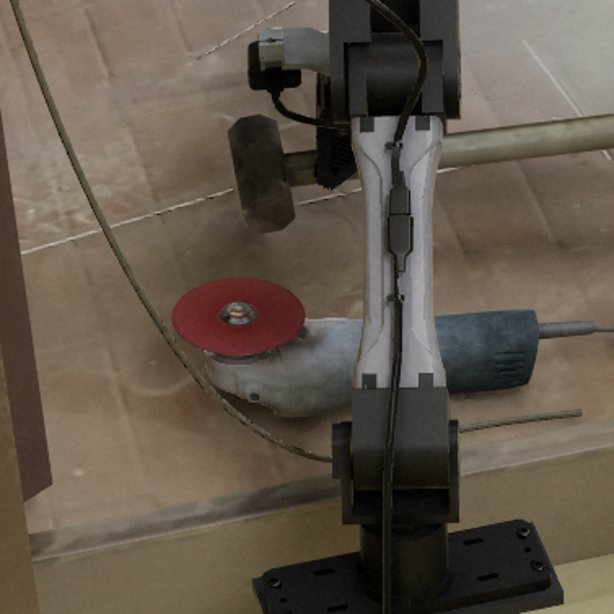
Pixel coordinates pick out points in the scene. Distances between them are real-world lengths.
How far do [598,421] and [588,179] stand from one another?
1.121 ft

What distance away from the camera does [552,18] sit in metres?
3.17

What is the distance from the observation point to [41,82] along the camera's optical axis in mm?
2339

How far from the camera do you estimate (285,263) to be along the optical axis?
2.91 m

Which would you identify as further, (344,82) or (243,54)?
(243,54)

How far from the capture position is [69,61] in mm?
3167

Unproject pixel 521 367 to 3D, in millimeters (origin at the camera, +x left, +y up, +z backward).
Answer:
(-165, -46, -2735)

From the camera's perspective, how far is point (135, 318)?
2.86m

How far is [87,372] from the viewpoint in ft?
9.23

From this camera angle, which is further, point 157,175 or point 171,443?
point 157,175

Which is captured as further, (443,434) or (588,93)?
(588,93)

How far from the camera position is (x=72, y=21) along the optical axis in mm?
3218

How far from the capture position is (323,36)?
9.327 ft

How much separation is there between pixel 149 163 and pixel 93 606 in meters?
0.52

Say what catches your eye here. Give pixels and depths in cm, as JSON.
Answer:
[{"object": "sledgehammer", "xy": [523, 145], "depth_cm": 286.6}]

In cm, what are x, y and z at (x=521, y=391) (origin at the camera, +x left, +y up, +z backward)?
(-16.6, -6.5, -275.9)

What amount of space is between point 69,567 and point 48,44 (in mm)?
715

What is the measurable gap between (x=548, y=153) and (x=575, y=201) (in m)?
0.09
